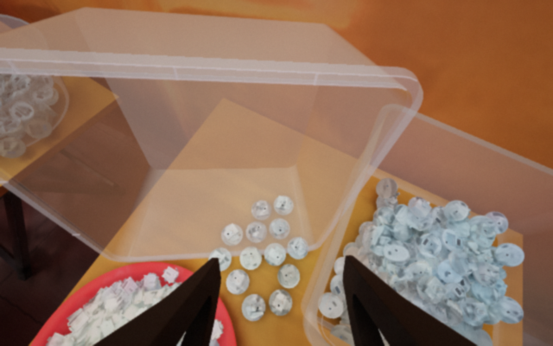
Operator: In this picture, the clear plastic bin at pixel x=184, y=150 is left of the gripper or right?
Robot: left
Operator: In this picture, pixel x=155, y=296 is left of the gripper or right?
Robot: left
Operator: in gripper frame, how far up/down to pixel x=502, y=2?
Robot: 0.132 metres up
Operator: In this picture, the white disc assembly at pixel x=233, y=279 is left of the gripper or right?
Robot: left
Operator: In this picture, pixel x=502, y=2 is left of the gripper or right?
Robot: right
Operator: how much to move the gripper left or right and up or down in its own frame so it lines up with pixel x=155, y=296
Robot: 0.156 metres left, then 0.181 metres down
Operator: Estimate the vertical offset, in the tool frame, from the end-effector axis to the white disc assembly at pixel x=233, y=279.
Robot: 0.188 metres down
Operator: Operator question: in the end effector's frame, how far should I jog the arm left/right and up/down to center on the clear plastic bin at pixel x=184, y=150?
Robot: 0.147 metres left, then 0.035 metres down
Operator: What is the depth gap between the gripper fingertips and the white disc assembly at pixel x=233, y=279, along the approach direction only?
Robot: around 0.167 metres
